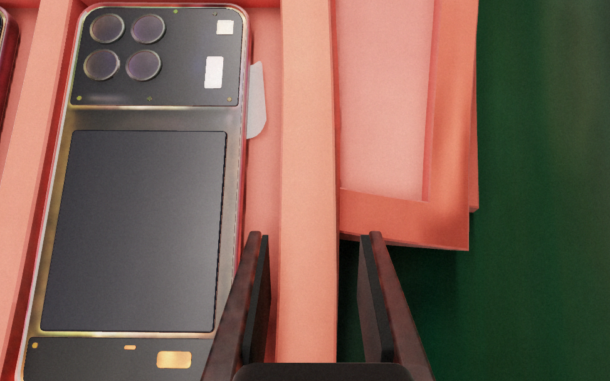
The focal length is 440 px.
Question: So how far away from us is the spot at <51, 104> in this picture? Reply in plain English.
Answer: The spot at <51, 104> lies at roughly 18.0 cm from the camera.

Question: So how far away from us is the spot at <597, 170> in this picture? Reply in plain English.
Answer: The spot at <597, 170> lies at roughly 25.3 cm from the camera.

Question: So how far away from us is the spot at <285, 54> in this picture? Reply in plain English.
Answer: The spot at <285, 54> lies at roughly 18.3 cm from the camera.

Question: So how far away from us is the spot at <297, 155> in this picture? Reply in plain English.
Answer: The spot at <297, 155> lies at roughly 17.0 cm from the camera.

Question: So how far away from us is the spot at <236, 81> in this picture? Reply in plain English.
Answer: The spot at <236, 81> lies at roughly 18.6 cm from the camera.

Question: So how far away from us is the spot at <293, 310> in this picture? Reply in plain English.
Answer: The spot at <293, 310> lies at roughly 15.3 cm from the camera.

